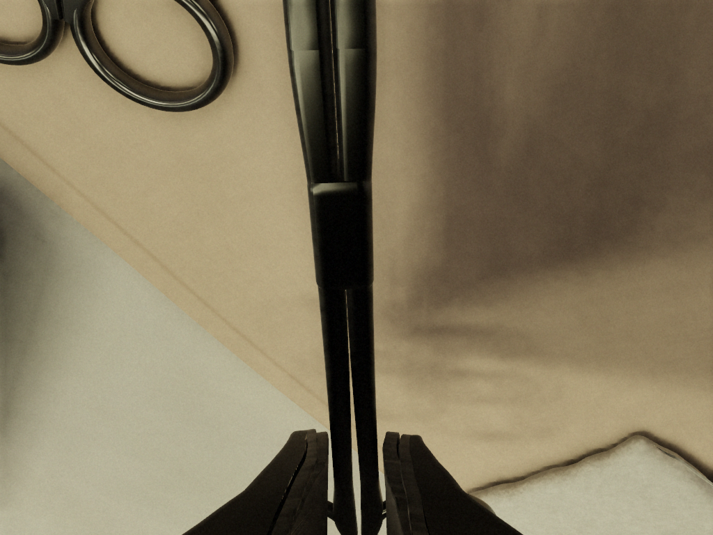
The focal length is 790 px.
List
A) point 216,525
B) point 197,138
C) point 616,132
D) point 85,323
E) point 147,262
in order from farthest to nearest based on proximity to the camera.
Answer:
point 85,323 > point 147,262 > point 197,138 > point 616,132 > point 216,525

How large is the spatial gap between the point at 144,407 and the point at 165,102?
12.6 cm

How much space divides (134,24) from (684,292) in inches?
4.18

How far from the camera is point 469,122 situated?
0.126 meters

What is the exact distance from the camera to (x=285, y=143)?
139mm

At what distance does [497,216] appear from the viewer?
140 millimetres

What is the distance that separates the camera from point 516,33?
0.368 feet

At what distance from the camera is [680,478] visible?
17.9 cm

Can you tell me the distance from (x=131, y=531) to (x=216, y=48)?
25.4 centimetres

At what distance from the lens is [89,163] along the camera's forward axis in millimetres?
155

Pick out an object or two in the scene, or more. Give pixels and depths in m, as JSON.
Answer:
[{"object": "long metal needle holder", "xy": [313, 102], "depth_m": 0.089}, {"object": "metal scissors", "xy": [200, 12], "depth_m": 0.118}]

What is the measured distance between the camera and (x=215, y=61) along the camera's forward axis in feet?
0.408

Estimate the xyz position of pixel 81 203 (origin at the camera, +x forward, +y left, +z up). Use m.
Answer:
(0.165, 0.057, 0.013)

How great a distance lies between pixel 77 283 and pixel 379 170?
93mm

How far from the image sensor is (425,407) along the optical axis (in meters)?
0.192

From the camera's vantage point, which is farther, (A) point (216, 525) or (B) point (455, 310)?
(B) point (455, 310)

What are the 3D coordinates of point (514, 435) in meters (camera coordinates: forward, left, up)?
(0.192, -0.039, -0.041)

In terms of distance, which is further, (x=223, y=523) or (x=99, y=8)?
(x=99, y=8)
